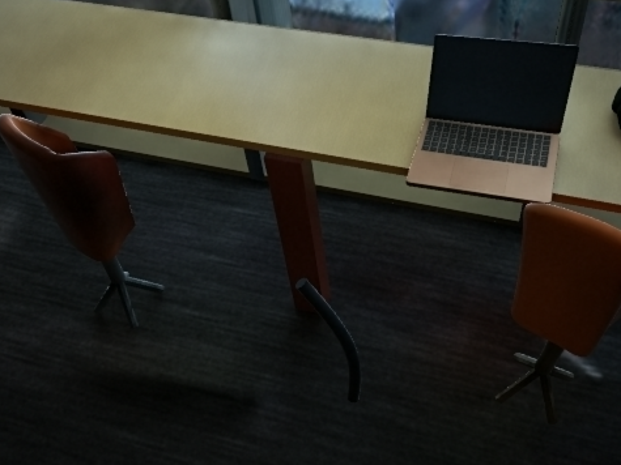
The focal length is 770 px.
Which one is deeper in the image, the surface at <234, 308> or the laptop @ <464, 129>? Answer in JSON. -> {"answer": "surface at <234, 308>"}
Seen from the camera, which is farther off, the surface at <258, 173> or the surface at <94, 199>? Answer in JSON. -> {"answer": "surface at <258, 173>"}
Looking from the camera, how much further away is the surface at <73, 20> than the surface at <368, 140> (centimetres)? Answer in JSON. -> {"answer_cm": 43}
